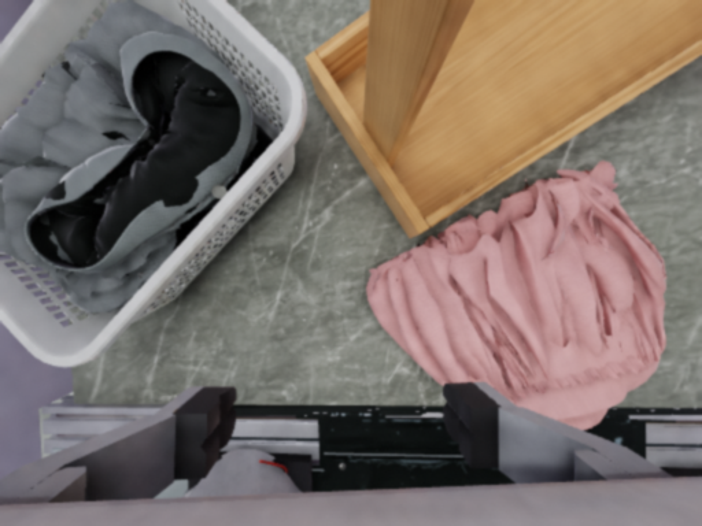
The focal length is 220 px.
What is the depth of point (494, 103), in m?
0.262
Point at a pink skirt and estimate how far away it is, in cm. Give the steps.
Pixel: (539, 308)
Opposite edges: (432, 377), (655, 248)
Apparent span = √((655 − 432)² + (377 − 248)²) = 258 px
True span ≈ 28.2 cm
Distance from the camera = focal length × true span / apparent span = 220 × 28.2 / 258 = 24.0 cm
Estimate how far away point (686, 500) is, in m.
0.030
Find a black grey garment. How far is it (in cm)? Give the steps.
Pixel: (126, 204)
Opposite edges: (35, 265), (203, 41)
Apparent span = √((203 − 35)² + (265 − 41)²) = 280 px
True span ≈ 26.6 cm
Distance from the camera = focal length × true span / apparent span = 220 × 26.6 / 280 = 20.9 cm
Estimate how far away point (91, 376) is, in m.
0.320
